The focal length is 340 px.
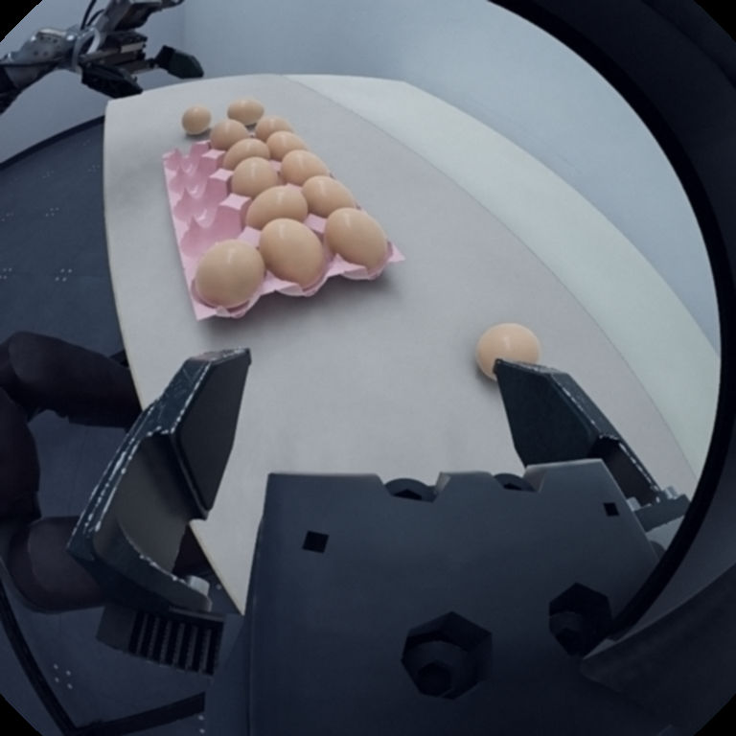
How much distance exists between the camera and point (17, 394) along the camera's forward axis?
0.767 feet

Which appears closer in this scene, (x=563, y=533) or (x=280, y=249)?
(x=563, y=533)

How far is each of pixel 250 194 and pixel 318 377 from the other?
0.501 feet

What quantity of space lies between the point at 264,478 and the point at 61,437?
44.82 inches

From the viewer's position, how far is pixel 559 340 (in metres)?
0.268

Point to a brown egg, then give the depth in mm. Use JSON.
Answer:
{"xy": [355, 241], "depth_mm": 204}

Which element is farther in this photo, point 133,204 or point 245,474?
point 133,204

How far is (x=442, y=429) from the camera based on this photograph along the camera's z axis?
20.0 centimetres

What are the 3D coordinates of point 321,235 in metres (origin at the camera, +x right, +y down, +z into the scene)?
(-0.031, -0.090, 0.216)

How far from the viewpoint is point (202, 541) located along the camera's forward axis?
0.141 metres

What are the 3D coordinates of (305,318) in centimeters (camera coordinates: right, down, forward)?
(-4.1, -3.2, 21.8)

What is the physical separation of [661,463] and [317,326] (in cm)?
33.8

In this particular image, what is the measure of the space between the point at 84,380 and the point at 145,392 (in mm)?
273

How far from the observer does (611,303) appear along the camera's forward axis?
334 mm

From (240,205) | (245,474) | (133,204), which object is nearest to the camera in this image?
(245,474)

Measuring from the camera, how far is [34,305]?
0.942 meters

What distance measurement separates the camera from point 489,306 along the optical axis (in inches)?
10.45

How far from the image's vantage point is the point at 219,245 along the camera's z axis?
0.167m
